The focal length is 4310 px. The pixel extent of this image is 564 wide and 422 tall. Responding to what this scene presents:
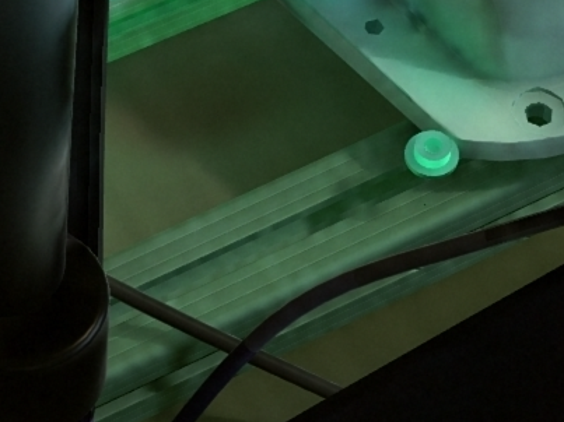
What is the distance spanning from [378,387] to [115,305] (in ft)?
0.71

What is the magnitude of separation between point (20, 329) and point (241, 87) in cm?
35.6

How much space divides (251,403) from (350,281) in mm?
242

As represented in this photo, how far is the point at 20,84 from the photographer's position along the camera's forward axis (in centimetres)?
94.4

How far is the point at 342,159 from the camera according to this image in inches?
51.53

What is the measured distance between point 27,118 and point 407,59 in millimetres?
354

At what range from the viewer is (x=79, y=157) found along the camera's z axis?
1010 millimetres

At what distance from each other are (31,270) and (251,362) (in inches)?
10.46

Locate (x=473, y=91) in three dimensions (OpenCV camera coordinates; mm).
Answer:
(57, -36, 1291)

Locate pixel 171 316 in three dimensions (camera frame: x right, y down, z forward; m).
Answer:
(-0.032, 0.031, 1.259)

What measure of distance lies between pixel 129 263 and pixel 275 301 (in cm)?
4.5

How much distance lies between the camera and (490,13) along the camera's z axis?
4.163 feet

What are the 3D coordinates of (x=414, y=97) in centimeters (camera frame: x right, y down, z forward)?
(4.0, -3.4, 128.9)

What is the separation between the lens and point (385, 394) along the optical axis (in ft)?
3.55

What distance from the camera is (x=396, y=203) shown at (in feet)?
4.27

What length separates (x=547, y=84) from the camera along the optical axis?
1293 mm

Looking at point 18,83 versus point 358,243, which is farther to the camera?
point 358,243

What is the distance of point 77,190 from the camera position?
3.351 feet

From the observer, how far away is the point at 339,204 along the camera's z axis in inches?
51.65
